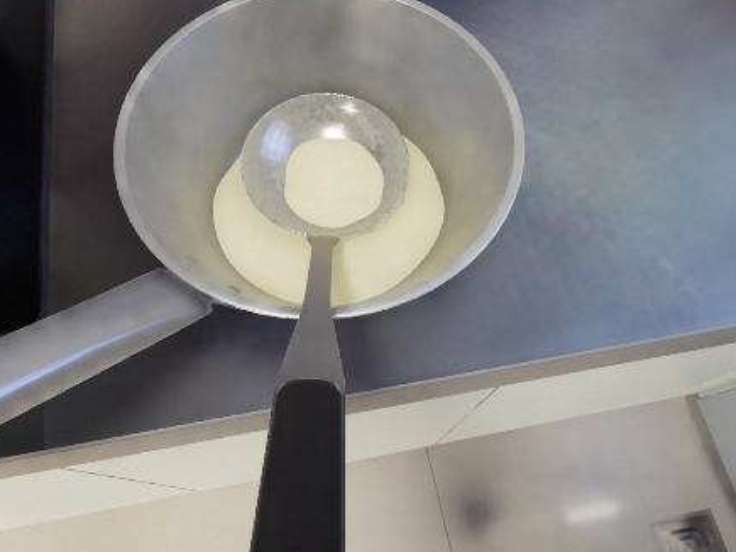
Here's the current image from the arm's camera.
Estimate the distance from the camera to the surface at (447, 400). I'd say 50.8 centimetres.
Report the point-to-point distance between the surface at (508, 204) and the surface at (447, 400). Somewhere around 31.9 centimetres.
13 centimetres — is the surface at (508, 204) closer than that to the camera? Yes or no? No
Estimate the distance from the camera to the surface at (215, 176). Roughly 29.6 centimetres.
the depth at the surface at (376, 290)? I'd estimate 27.0 centimetres.
